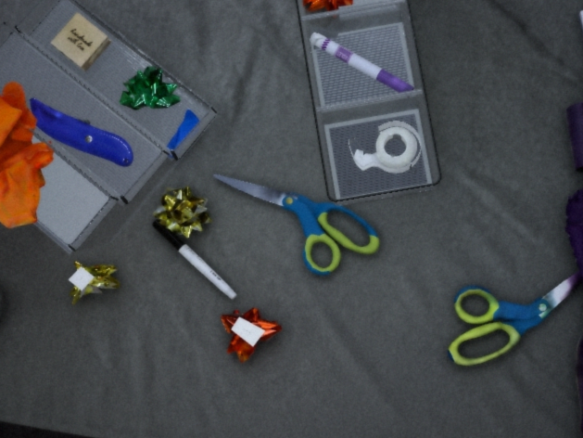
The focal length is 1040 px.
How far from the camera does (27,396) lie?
1210 millimetres

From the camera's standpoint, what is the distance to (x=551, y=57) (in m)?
1.218

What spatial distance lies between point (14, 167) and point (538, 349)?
0.614 m

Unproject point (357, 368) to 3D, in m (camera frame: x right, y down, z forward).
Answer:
(0.074, 0.169, 1.177)

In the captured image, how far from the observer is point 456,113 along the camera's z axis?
1218 mm

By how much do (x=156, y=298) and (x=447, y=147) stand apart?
382 mm

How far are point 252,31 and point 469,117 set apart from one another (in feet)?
0.923

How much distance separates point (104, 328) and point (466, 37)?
548 mm

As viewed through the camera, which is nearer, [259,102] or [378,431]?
[378,431]

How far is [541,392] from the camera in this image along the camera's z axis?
115.3cm

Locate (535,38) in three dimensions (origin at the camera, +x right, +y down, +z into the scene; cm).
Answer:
(28.8, -21.3, 122.3)

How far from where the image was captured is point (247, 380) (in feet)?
3.897

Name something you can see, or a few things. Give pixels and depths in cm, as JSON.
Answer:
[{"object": "white tape roll", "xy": [371, 160], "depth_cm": 121.3}, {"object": "white purple marker", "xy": [330, 47], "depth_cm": 123.0}, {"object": "tan small wooden stamp", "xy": [82, 33], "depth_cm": 124.8}, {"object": "orange cloth", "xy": [13, 169], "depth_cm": 114.5}]

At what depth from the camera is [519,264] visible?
3.873 ft

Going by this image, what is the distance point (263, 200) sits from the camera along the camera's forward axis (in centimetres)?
122.3

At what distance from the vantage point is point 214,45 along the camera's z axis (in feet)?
4.148
